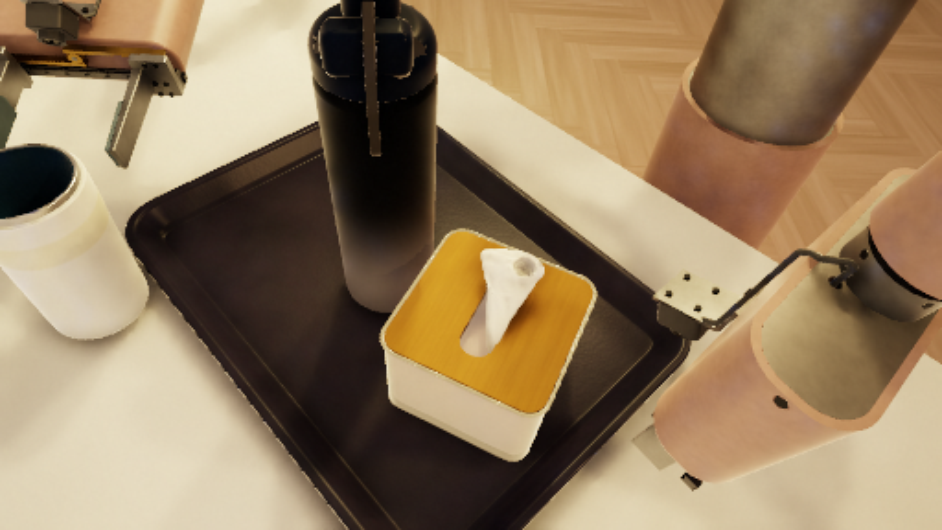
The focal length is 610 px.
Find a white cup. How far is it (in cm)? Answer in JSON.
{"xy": [46, 221], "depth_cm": 37.4}
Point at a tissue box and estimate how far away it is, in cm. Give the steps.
Position in the image: (481, 346)
Opposite edges: (437, 426), (522, 251)
Size in pixels = √((522 − 437)² + (426 − 251)²) = 195 px
Actual size ≈ 13.8 cm
Distance from the camera = focal length × actual size ÷ size in pixels = 610 × 13.8 ÷ 195 = 43.2 cm
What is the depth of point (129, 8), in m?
0.46
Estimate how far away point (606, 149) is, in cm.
186.6
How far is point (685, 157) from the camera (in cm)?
69.0
